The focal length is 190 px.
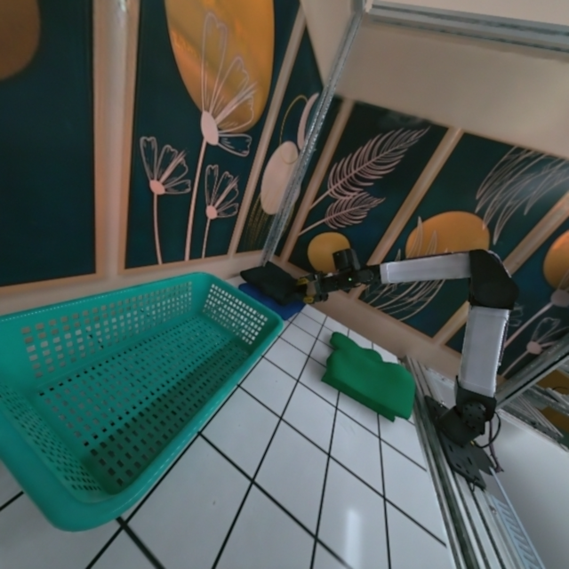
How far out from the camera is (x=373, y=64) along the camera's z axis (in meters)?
0.600

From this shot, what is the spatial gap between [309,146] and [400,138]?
30.1 cm

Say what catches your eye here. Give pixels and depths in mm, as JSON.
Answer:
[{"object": "teal plastic basket", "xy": [80, 492], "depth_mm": 152}]

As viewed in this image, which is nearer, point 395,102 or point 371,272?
point 371,272

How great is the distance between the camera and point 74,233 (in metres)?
0.279

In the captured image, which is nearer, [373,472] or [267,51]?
[373,472]

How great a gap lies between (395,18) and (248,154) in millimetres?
583

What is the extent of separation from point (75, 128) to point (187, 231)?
0.231m

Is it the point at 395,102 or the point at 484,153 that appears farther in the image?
the point at 395,102

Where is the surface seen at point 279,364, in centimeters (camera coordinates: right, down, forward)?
(-1.2, 19.6, 46.1)

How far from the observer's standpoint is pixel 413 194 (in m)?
0.638

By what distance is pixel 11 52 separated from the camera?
0.582ft

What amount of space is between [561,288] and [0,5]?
1.172 metres

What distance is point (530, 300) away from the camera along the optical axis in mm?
589

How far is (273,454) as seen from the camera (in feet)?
0.972

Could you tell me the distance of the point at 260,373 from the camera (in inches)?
16.39

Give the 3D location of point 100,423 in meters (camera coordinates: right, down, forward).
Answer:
(-0.245, 0.185, 0.248)

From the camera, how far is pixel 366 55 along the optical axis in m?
0.602
